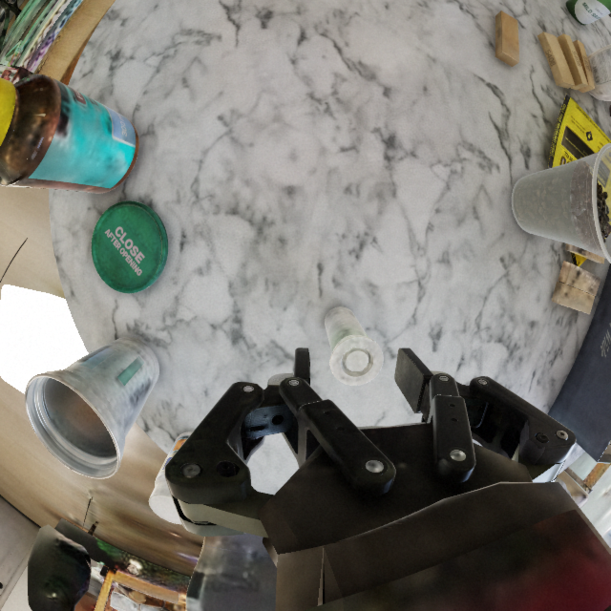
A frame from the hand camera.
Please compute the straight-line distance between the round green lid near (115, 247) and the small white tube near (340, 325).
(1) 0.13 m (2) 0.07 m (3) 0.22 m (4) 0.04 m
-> 3
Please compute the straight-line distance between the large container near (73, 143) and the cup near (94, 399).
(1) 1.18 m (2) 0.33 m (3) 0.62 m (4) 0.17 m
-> 4
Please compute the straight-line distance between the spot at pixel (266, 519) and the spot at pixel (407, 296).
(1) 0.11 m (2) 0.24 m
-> 2
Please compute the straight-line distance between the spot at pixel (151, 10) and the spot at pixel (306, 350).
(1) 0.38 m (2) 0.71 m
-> 1
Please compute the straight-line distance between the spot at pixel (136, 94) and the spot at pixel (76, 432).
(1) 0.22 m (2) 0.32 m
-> 2
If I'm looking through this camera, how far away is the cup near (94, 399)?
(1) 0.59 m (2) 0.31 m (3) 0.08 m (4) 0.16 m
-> 4
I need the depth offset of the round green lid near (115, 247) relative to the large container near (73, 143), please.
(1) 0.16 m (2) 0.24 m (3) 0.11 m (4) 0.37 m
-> 3
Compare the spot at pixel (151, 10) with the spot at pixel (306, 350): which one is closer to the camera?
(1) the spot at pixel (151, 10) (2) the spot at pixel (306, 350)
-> 2
